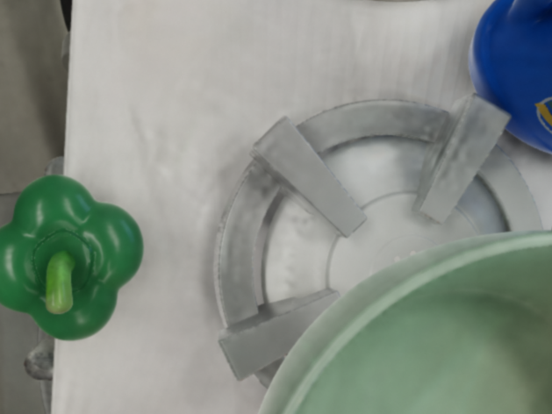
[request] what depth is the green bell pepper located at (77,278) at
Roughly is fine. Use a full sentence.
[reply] The green bell pepper located at (77,278) has a depth from the camera of 8 inches.
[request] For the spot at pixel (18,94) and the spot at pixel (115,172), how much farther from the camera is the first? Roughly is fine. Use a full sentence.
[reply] Compared with the spot at pixel (115,172), the spot at pixel (18,94) is farther from the lens by 33 inches.
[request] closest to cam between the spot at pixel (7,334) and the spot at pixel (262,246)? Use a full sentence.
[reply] When the spot at pixel (7,334) and the spot at pixel (262,246) are compared by distance to the camera, the closer is the spot at pixel (262,246).
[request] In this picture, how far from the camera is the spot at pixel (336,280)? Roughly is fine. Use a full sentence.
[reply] Measured from the camera, the spot at pixel (336,280) is 10 inches away.
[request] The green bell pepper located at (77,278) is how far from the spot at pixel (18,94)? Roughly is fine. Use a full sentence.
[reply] distance from the spot at pixel (18,94) to the green bell pepper located at (77,278) is roughly 39 inches
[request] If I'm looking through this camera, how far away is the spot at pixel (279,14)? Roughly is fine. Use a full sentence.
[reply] The range from the camera to the spot at pixel (279,14) is 10 inches.
